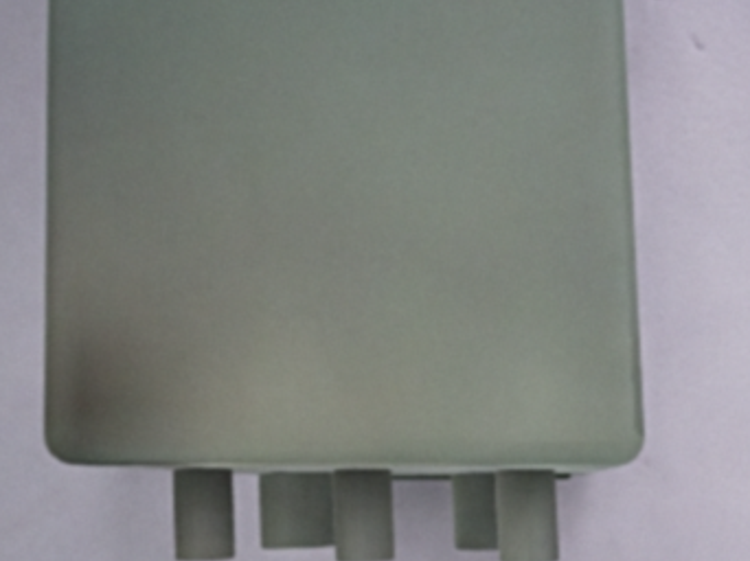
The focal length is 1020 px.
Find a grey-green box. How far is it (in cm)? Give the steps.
Pixel: (279, 283)
Endpoints: (43, 261), (635, 261)
Size in pixels = 635 - 43 = 592 px
Actual size ≈ 8.0 cm
Distance = focal length * actual size / size in pixels = 1020 * 8.0 / 592 = 13.8 cm
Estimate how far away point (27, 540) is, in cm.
29.6
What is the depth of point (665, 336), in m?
0.287
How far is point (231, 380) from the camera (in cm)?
13.7
